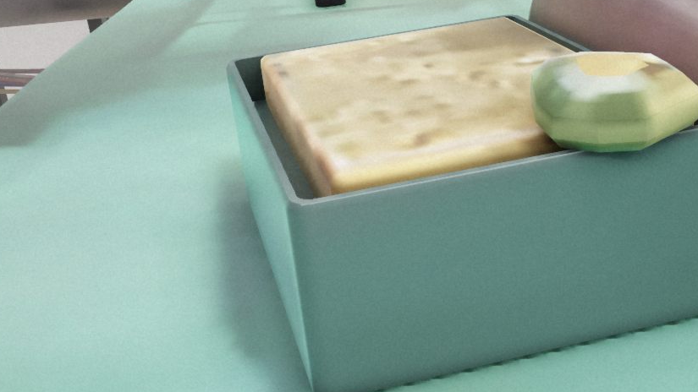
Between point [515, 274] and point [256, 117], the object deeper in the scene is point [256, 117].
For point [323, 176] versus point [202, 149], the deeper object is point [202, 149].
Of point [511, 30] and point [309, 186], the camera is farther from point [511, 30].
